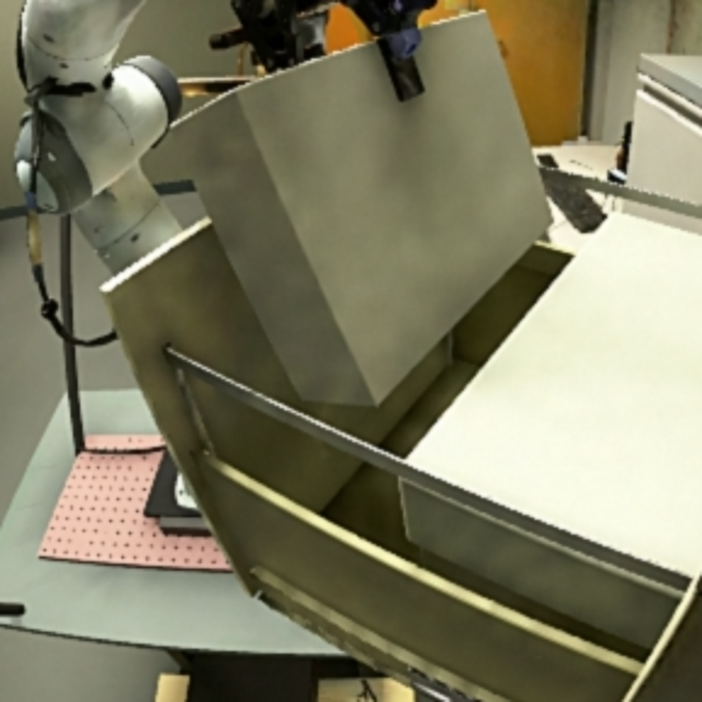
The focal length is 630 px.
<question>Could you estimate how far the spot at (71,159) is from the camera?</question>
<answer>591 mm.</answer>
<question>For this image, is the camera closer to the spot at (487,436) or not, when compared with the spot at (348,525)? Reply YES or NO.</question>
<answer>YES.</answer>
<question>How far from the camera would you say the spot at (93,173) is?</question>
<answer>620 mm.</answer>
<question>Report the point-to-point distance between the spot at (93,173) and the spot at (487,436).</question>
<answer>524 mm.</answer>
